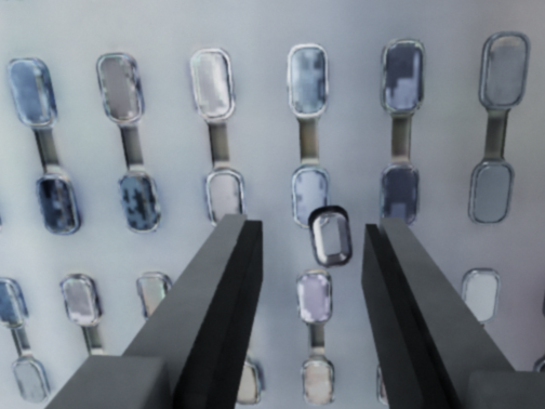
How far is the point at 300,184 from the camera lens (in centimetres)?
9.8

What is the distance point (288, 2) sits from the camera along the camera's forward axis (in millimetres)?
88

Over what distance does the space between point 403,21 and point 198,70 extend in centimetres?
4.4

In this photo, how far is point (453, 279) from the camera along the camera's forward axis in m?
0.103

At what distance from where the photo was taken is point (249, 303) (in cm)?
6.3

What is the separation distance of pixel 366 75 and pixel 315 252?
0.041 metres

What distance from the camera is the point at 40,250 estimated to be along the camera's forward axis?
0.366 feet

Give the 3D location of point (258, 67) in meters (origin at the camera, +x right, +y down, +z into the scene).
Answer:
(-0.003, -0.029, 0.092)

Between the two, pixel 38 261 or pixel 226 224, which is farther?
pixel 38 261

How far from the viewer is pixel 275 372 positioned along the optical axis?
11.7 cm

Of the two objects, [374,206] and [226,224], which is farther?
[374,206]

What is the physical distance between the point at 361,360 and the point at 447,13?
0.086 m

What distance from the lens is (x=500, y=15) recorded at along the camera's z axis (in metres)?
0.085

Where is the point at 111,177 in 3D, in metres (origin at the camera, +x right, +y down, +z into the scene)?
(-0.038, -0.006, 0.104)

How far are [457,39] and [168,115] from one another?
0.210 feet

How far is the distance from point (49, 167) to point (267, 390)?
0.267ft

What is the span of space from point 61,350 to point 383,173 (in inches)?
3.92

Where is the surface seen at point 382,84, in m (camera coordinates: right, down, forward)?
(0.023, -0.025, 0.090)

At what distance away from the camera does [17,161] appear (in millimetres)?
105

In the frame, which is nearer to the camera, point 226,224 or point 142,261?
point 226,224

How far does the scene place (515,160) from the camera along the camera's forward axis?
93 millimetres
